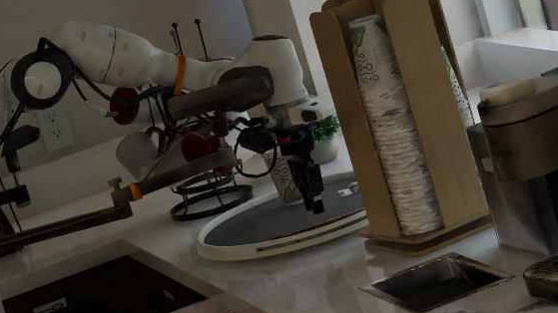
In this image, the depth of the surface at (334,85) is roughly 4.3 m.
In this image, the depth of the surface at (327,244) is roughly 4.5 m.
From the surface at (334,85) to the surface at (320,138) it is 0.9 m.
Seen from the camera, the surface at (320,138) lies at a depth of 5.2 m.
